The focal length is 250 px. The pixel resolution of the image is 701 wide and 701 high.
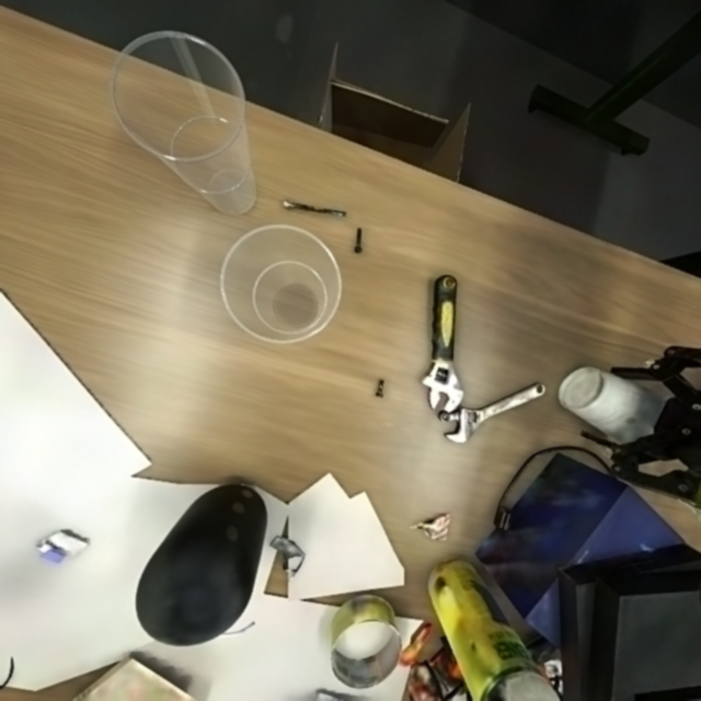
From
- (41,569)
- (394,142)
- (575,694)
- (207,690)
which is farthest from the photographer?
(394,142)

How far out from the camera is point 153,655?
286 millimetres

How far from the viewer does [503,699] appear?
0.680 feet

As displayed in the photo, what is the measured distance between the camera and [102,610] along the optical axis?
0.913 feet

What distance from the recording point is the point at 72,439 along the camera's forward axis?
0.889ft

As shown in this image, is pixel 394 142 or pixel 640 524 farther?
pixel 394 142

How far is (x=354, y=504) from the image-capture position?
1.021ft

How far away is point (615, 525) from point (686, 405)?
0.141 meters

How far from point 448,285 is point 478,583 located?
359mm

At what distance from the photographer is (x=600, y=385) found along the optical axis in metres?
0.299

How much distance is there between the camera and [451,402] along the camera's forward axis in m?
0.318

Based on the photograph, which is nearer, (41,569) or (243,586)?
(243,586)

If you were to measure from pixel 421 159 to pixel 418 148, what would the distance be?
0.046 m

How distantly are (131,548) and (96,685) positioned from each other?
132 mm

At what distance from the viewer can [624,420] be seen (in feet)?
0.945

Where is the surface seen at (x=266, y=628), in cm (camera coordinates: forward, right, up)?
(30.1, -10.0, -33.2)

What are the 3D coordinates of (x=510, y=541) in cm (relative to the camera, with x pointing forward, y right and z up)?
(31.4, 20.0, -23.8)

